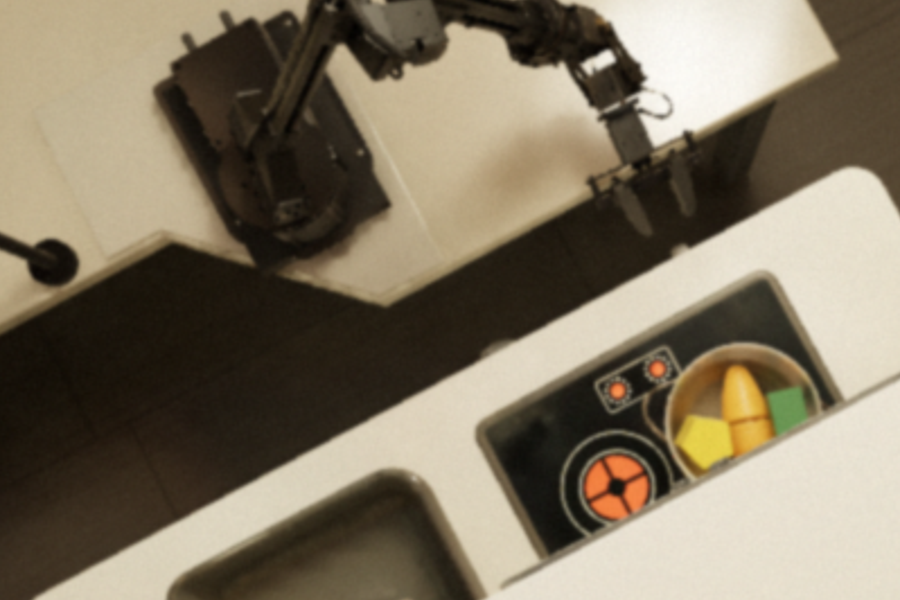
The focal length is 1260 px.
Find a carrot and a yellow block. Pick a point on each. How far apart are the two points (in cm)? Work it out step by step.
Carrot: at (736, 398), depth ~ 99.3 cm
Yellow block: at (698, 447), depth ~ 98.2 cm
Gap in the image plane ~ 5.0 cm
Depth gap = 99.3 - 98.2 = 1.1 cm
Distance = sqrt(gap in the image plane**2 + depth gap**2) = sqrt(5.0**2 + 1.1**2) = 5.1 cm
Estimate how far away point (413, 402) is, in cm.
104.3
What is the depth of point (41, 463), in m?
1.620
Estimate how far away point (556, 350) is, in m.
1.041
